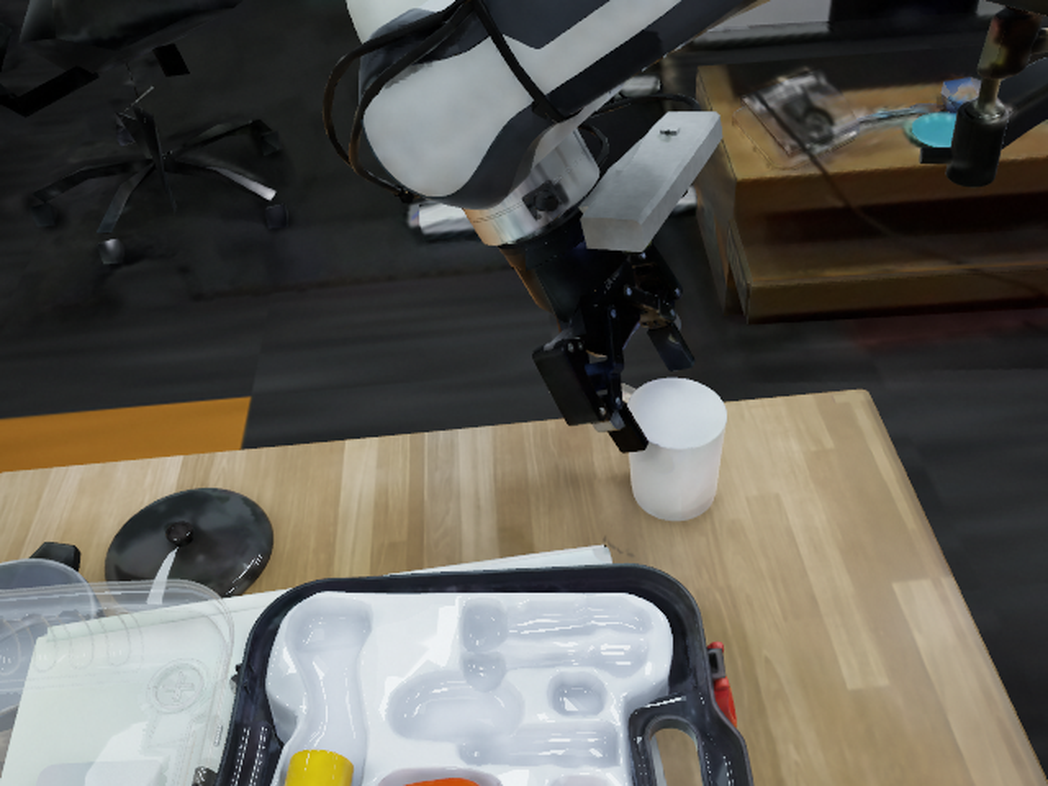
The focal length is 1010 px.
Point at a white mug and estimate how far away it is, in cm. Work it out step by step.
Position in the image: (673, 411)
Opposite edges: (671, 378), (686, 520)
Size in the image = √((686 − 671)² + (520 − 378)²) = 143 px
Physical size ≈ 10.6 cm
Distance = focal length × physical size / size in the image = 1010 × 10.6 / 143 = 74.9 cm
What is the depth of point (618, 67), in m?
0.41
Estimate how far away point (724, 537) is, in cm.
74.0
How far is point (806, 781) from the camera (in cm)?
60.2
